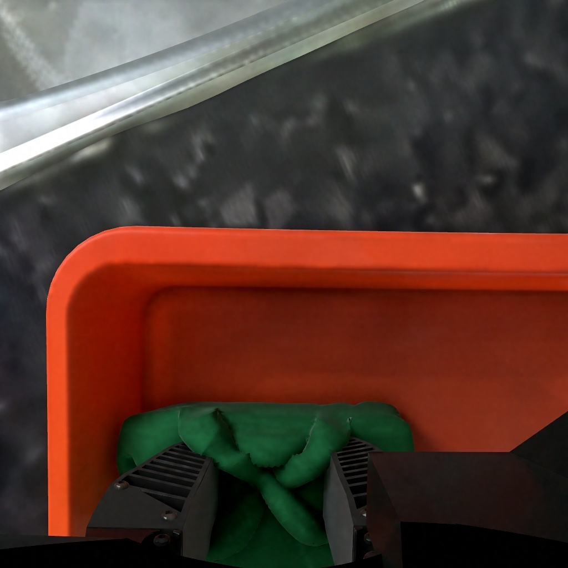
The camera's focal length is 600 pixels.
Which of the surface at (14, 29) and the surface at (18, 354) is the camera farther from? surface at (14, 29)
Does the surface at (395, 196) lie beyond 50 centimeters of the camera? No
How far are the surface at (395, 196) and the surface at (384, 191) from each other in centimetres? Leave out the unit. 0.5
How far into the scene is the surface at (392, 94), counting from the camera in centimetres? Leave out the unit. 24.1
